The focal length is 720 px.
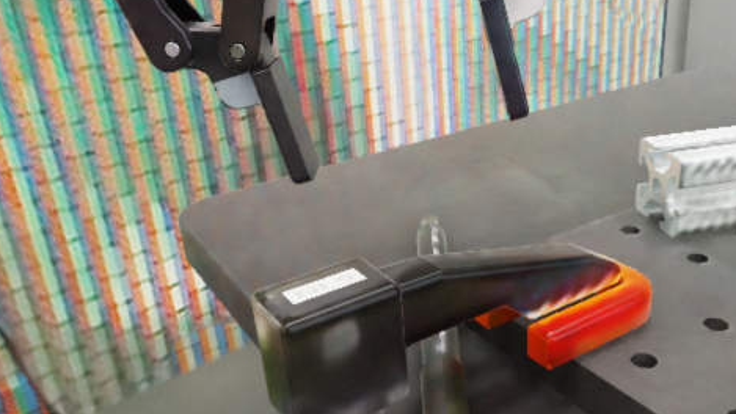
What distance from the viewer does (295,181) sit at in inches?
8.94

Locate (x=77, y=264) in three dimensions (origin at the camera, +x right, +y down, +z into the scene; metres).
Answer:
(-0.404, 0.080, 1.014)

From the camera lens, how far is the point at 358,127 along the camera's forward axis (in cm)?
124.9

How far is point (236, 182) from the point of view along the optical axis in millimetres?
1132

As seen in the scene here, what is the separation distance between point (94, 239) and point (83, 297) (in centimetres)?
8.6

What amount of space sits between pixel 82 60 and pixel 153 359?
0.46 meters

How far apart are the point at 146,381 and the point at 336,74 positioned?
1.887ft

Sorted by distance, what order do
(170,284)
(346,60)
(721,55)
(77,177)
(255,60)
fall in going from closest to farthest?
(255,60)
(77,177)
(170,284)
(346,60)
(721,55)

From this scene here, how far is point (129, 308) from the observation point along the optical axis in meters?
1.08

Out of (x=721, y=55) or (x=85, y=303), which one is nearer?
(x=85, y=303)

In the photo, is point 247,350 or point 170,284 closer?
point 170,284

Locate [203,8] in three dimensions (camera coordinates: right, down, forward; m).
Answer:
(-0.232, -0.280, 1.029)

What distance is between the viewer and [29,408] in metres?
1.02

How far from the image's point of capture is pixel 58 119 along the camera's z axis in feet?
3.12

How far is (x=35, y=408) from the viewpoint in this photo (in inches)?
40.54

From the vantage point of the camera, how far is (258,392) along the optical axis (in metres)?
1.26

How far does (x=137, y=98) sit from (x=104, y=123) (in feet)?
0.18

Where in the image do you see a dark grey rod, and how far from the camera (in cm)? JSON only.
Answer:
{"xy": [446, 411], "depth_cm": 15.7}
